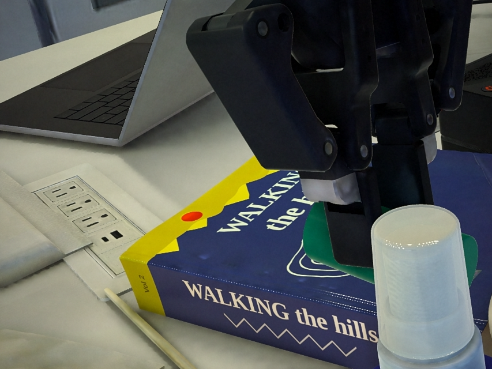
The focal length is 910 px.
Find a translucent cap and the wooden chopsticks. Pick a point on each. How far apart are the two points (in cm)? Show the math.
Translucent cap: pixel (409, 297), depth ≈ 21.7 cm
Wooden chopsticks: pixel (173, 356), depth ≈ 51.5 cm
Difference in the image plane ≈ 12.0 cm
Depth difference = 51.5 − 21.7 = 29.8 cm
Distance = √(difference in the image plane² + depth difference²) = √(12.0² + 29.8²) = 32.1 cm
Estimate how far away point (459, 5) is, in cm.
35.2
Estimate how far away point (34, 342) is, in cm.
55.3
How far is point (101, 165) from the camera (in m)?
0.81
